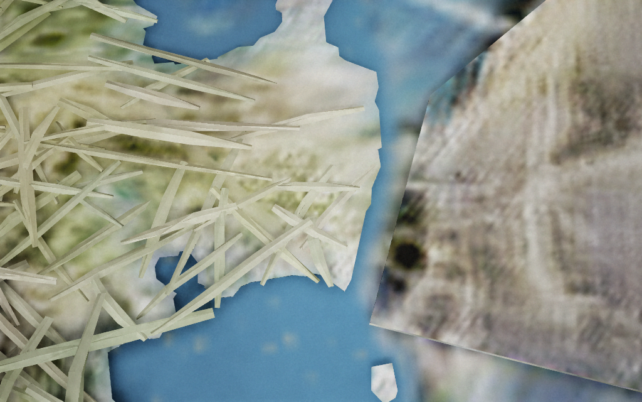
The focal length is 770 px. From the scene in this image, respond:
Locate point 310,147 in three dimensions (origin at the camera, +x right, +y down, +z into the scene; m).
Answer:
(-0.003, -0.015, 0.209)

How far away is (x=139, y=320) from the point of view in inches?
7.54

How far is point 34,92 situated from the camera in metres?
0.212

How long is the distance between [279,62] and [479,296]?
85mm

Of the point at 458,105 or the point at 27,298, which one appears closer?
the point at 27,298

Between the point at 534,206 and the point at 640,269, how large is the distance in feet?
0.102

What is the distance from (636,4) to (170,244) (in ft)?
0.495

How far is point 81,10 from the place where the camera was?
0.222 metres

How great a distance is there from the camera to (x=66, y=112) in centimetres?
21.0

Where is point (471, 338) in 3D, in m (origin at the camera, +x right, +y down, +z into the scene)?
(0.038, 0.034, 0.192)

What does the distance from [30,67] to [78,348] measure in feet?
0.265

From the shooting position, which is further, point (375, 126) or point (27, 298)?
point (375, 126)

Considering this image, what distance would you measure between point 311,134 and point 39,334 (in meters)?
0.086

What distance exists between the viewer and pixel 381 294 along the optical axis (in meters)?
0.195

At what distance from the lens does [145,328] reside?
0.619 ft

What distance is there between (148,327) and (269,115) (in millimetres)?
65

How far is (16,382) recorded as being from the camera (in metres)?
0.185

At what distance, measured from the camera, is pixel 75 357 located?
0.183m

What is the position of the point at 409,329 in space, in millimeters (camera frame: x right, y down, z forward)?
(22, 32, 192)

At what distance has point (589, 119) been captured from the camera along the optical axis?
214mm
